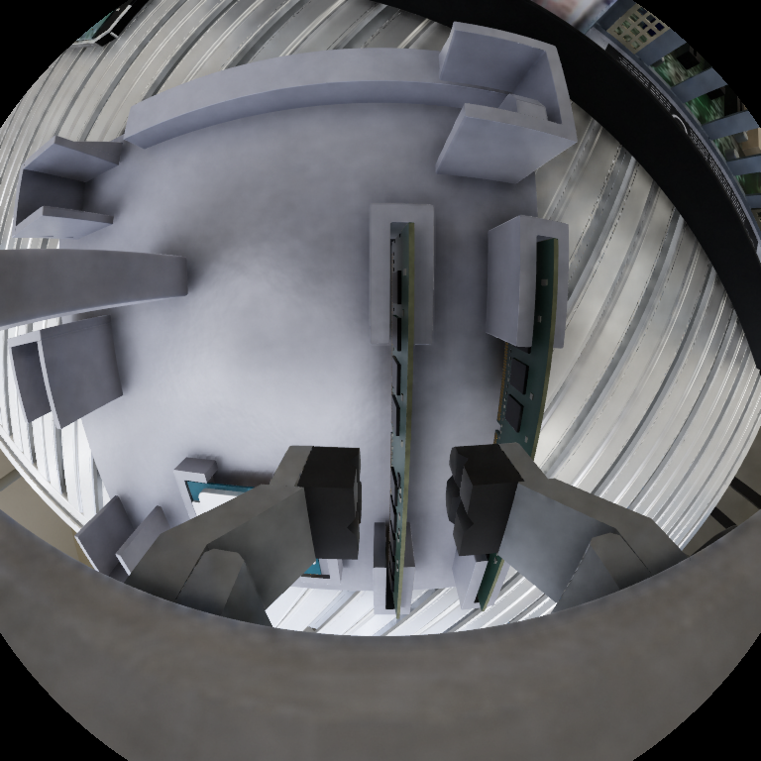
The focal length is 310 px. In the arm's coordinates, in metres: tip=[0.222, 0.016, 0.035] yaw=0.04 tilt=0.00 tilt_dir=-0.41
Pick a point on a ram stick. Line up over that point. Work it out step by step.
Ram stick: pixel (403, 293)
Going straight down, the gripper lands at: (401, 445)
Gap right in the image: about 0.001 m
Gap up in the image: about 0.038 m
Image right, in the arm's axes = (cos(yaw), sin(yaw)) = (cos(0.04), sin(0.04)) = (0.999, 0.040)
Image up, in the arm's axes = (-sin(yaw), cos(yaw)) = (-0.040, 0.999)
Move = gap right * image right + gap up * image up = 0.001 * (0.999, 0.040) + 0.038 * (-0.040, 0.999) = (-0.001, 0.038) m
Target = tip + move = (0.222, 0.016) + (-0.001, 0.038) = (0.221, 0.054) m
Length of the move = sqrt((-0.001)^2 + 0.038^2) = 0.038 m
Lined up already (within 0.02 m)? 0.038 >= 0.02, so no
